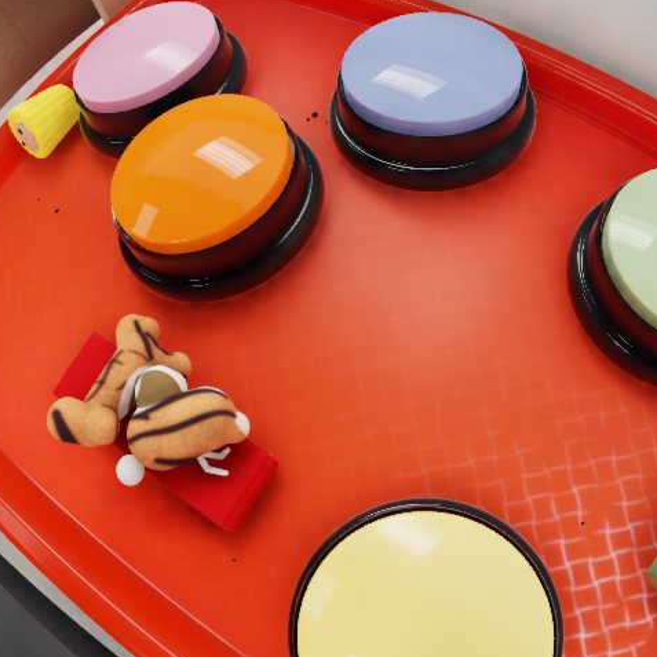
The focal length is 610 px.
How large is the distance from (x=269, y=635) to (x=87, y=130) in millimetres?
239

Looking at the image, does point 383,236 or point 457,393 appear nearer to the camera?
point 457,393

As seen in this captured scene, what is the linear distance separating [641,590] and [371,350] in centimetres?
12.5

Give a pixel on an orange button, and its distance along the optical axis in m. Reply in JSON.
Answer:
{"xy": [208, 164], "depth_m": 0.217}

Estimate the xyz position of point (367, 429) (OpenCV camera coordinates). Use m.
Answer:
(0.013, 0.034, 0.206)

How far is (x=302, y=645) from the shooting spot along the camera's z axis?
0.148 m

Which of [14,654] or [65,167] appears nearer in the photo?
[14,654]

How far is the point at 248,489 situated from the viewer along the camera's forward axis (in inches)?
7.55

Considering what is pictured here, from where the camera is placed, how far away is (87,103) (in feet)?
0.852

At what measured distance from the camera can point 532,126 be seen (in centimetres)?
23.6

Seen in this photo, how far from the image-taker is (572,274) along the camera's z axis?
206 mm

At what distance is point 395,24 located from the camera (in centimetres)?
23.8

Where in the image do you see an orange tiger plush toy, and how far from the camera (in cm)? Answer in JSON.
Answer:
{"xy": [137, 372], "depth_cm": 20.2}

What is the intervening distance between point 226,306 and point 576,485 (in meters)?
0.144

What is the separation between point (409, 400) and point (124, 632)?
4.95 inches

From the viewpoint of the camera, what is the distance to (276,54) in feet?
0.963

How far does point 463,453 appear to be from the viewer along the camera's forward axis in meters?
0.197

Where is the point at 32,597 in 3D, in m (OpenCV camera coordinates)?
(-0.123, 0.096, 0.209)

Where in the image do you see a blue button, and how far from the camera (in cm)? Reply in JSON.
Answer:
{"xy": [411, 106], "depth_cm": 21.6}
